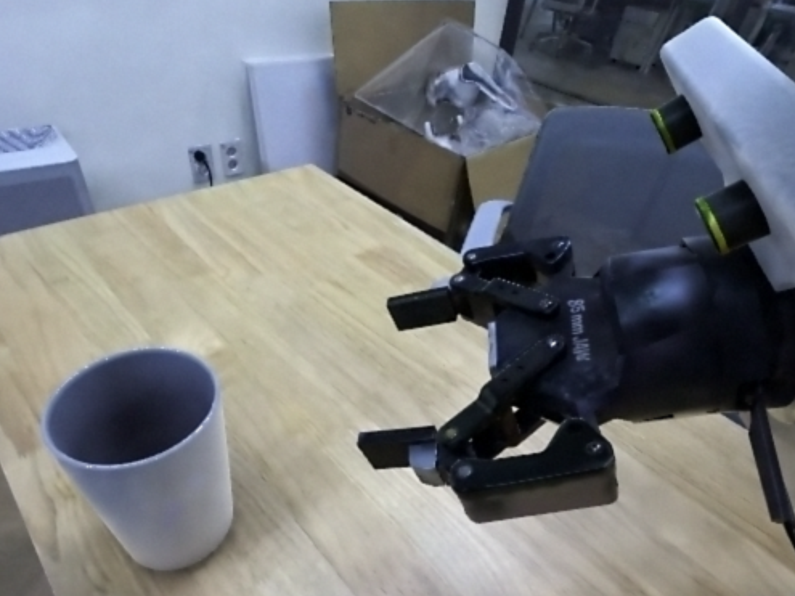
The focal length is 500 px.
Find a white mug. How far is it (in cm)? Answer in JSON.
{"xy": [177, 503], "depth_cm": 26.9}
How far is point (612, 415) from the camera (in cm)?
19.9
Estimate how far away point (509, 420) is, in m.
0.207
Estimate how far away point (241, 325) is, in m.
0.504
